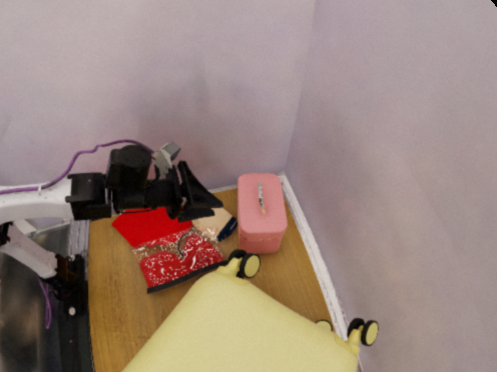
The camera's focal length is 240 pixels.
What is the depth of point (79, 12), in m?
0.276
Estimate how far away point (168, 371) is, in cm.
33.8
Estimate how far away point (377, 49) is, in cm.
27.8
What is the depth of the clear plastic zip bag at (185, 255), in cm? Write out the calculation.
Real size: about 24.7 cm
Edge pixels: (140, 270), (220, 244)
Size in pixels = sqrt((220 - 140)^2 + (270 - 244)^2) = 84 px
Distance = focal length * real size / size in pixels = 240 * 24.7 / 84 = 70.6 cm
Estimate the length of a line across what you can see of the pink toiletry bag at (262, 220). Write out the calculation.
Real size: about 23.0 cm
Edge pixels: (262, 173), (262, 252)
Size in pixels = 252 - 173 = 79 px
